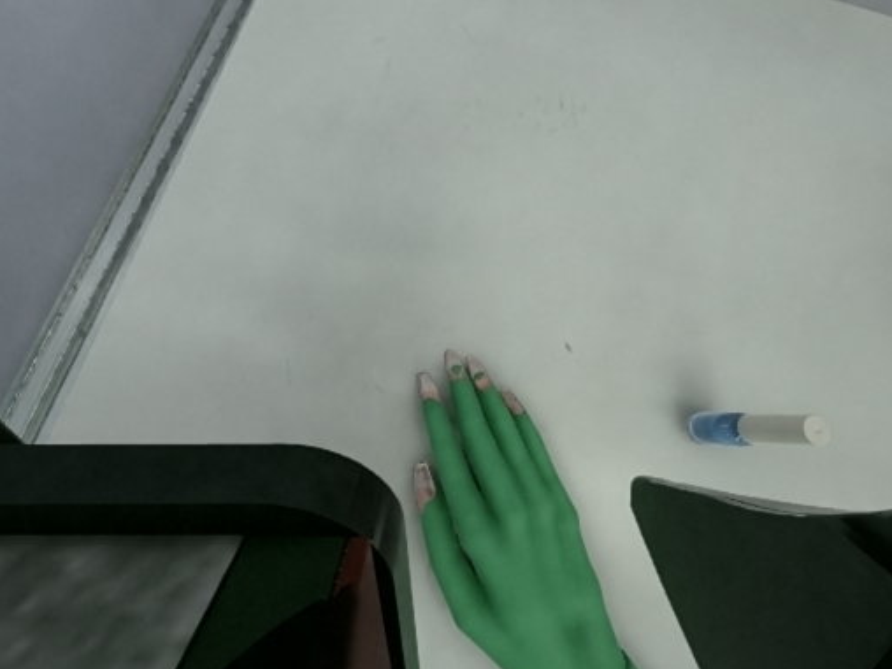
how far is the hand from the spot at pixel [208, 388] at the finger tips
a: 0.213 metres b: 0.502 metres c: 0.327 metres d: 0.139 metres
a: 0.213 metres
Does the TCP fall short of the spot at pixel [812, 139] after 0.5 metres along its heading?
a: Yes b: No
b: No
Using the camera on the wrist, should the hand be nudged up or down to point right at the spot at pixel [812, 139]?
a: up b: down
a: up
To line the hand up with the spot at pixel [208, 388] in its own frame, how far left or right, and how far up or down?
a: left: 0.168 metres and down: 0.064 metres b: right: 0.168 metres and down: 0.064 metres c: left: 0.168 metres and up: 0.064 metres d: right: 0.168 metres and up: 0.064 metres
a: left: 0.168 metres and down: 0.064 metres
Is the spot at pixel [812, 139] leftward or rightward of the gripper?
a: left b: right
b: right
